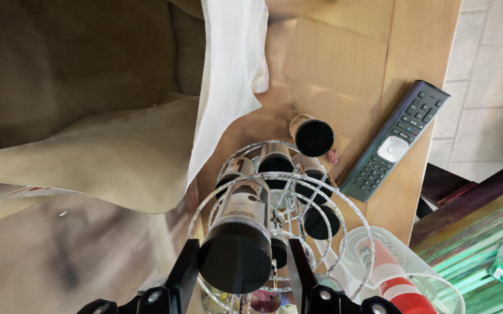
Q: am I lined up on the silver wire stand near (278,201) to within 2 inches
A: yes
Q: to point at the dark remote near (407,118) how must the gripper move in left right and up down
Give it in inches. Leave out the unit. Positive means right and down.
A: [8.7, -3.2]
Q: In tool terms, how much left/right and up/down until the tool tip points at pixel (388,113) (inches)? Leave out the unit. Count right and down as positive.
A: [8.4, -3.5]
Q: how far in front of the tool tip is the silver wire stand near (278,201), along the approach
Give it in inches. Leave out the unit.
A: 3.0
Q: From the tips of the fingers, how far forward along the approach axis is the dark remote (inches)? Leave out the unit.
A: 6.4
